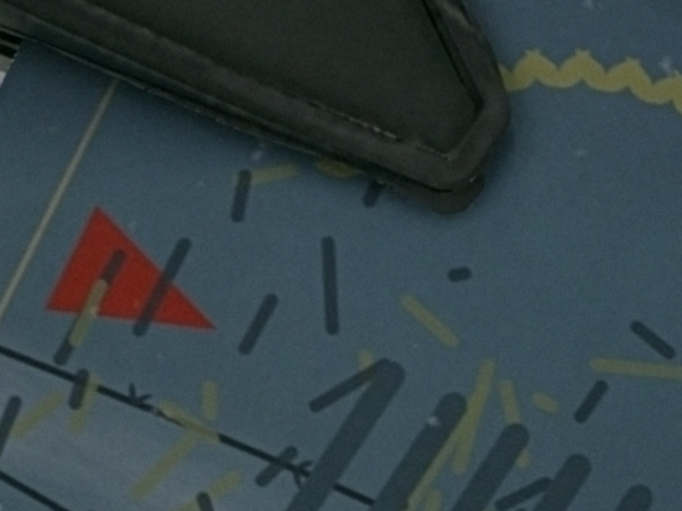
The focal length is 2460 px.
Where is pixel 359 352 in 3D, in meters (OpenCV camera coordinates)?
(0.002, 0.011, 0.278)

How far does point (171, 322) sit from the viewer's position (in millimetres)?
276

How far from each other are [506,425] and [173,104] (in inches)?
2.06

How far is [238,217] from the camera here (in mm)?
277

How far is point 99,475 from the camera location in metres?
0.27

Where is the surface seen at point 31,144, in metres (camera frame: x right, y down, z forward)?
(-0.035, -0.013, 0.275)

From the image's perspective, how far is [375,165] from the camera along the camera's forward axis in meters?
0.27

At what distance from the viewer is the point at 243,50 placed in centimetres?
27.4

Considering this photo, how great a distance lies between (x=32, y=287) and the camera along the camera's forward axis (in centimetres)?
27.4

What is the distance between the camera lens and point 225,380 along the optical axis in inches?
10.86

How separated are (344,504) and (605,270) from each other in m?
0.04

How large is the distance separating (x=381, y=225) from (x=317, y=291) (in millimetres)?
10

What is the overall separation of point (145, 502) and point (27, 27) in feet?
0.18

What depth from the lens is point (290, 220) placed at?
0.912ft

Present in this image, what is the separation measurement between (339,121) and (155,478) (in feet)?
0.15

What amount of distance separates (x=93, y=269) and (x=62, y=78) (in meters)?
0.02

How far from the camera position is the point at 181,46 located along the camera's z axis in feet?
0.87

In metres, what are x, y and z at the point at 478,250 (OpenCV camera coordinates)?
(0.016, -0.001, 0.280)
